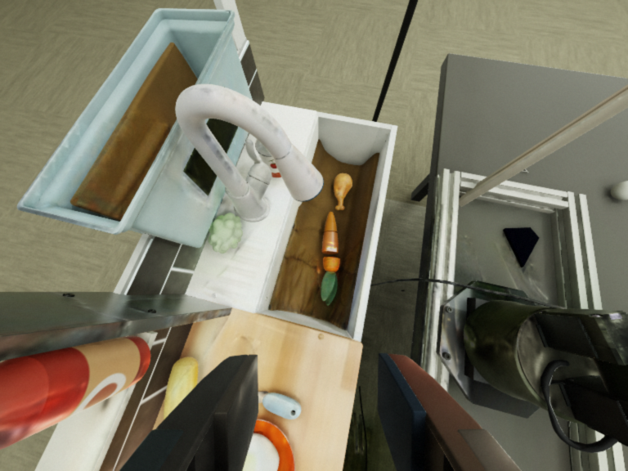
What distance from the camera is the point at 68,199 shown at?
0.605 feet

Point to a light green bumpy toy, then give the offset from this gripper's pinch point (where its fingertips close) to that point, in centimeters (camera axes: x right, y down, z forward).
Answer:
[231,228], offset (-11.9, -7.0, 19.9)

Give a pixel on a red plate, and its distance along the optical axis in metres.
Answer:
[277, 435], 0.240 metres

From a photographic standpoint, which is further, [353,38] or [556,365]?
[353,38]

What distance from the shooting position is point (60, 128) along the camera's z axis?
1.10 metres

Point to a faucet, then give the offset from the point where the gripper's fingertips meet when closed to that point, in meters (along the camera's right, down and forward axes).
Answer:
[233,112], offset (-0.054, -0.139, 0.046)

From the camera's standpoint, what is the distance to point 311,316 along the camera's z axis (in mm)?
411

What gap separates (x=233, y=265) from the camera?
0.31m

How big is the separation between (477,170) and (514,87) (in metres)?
0.24

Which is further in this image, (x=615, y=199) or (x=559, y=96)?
(x=559, y=96)

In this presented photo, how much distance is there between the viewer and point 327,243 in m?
0.41

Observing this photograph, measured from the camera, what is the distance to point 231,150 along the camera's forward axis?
0.902 feet

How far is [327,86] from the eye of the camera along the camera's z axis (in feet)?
3.76

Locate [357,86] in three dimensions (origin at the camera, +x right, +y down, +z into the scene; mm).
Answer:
(251, -857, 1142)

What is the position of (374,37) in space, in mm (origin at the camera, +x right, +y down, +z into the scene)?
(378, -1248, 1252)

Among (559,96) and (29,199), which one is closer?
(29,199)

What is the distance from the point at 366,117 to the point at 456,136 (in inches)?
31.99

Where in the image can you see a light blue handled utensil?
(271, 405)

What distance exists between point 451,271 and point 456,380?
0.14 m

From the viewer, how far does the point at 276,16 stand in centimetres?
132.7

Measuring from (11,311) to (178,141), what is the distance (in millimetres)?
157

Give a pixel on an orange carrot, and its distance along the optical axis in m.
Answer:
(330, 291), 0.388 m
